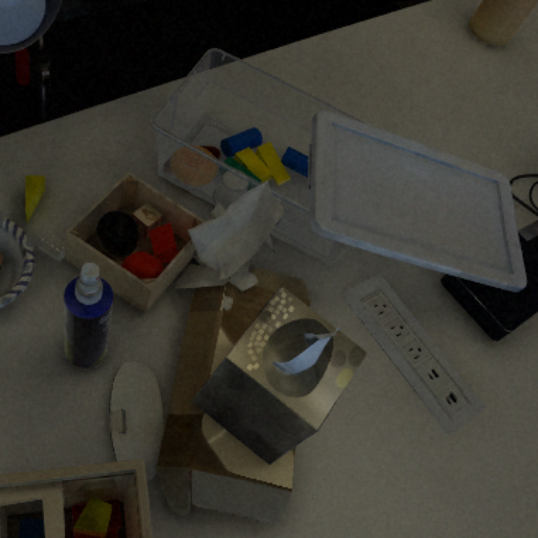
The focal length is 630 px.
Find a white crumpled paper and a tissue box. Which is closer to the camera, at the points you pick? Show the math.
White crumpled paper: at (216, 260), depth ≈ 79.3 cm
Tissue box: at (300, 400), depth ≈ 60.0 cm
Comparison: 60.0 < 79.3
Closer to the camera: tissue box
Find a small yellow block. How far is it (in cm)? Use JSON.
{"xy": [36, 189], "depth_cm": 83.8}
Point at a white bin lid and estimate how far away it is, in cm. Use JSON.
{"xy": [346, 181], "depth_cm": 82.6}
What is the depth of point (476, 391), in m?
0.858
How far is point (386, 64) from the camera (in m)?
1.184
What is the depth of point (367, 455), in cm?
77.8
